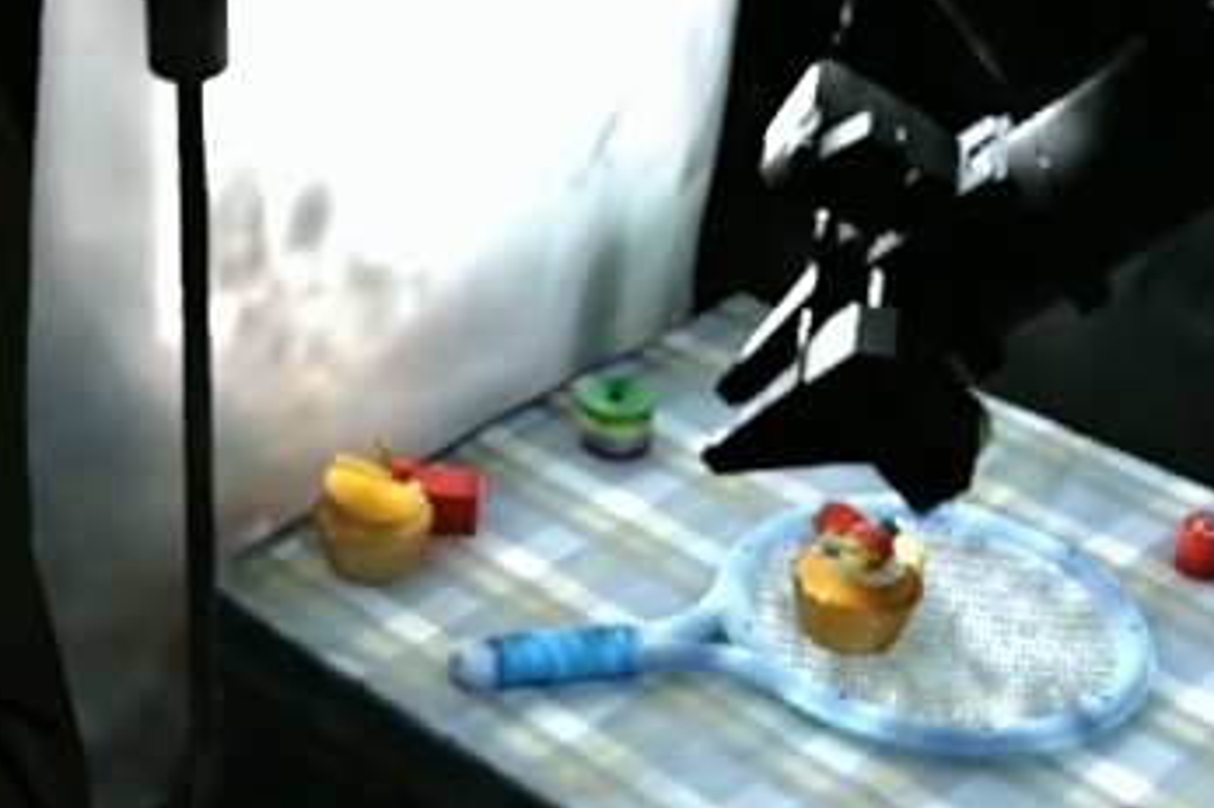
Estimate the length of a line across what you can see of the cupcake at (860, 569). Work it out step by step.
Actual span ≈ 7.6 cm
Edges: (831, 653), (878, 521)
Span in pixels = √((878 - 831)² + (653 - 521)²) = 140 px
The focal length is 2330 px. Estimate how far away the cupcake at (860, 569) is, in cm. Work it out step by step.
Depth = focal length × actual span / span in pixels = 2330 × 7.6 / 140 = 126.5 cm
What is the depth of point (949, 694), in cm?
122.4
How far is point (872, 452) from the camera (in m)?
0.740
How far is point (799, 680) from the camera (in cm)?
120.3
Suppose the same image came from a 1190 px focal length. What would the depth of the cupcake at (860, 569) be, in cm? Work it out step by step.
Depth = focal length × actual span / span in pixels = 1190 × 7.6 / 140 = 64.6 cm
